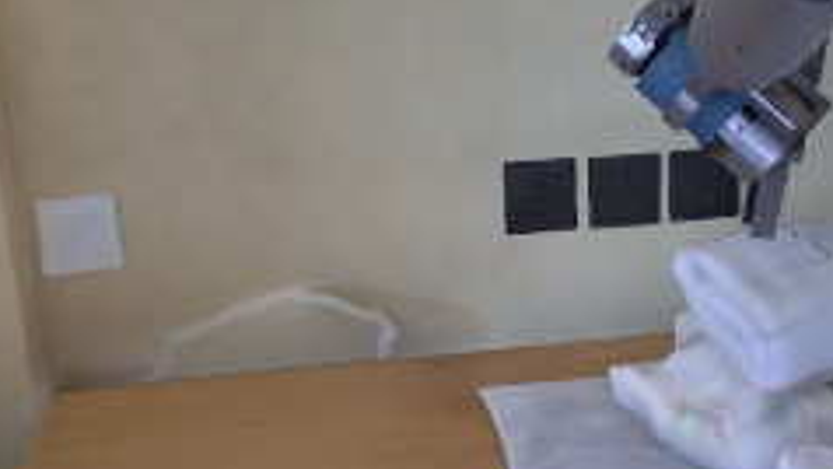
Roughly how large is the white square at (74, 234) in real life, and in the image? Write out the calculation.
True span ≈ 8.7 cm
Edges: (38, 238), (118, 231)
Apparent span = √((118 - 38)² + (238 - 231)²) = 80 px
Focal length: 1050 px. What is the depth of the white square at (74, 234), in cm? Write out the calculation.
Depth = focal length · true span / apparent span = 1050 · 8.7 / 80 = 114.2 cm
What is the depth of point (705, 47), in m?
0.62
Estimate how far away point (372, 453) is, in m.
1.05
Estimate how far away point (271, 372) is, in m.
1.26
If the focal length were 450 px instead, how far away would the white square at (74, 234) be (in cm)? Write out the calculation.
Depth = focal length · true span / apparent span = 450 · 8.7 / 80 = 48.9 cm
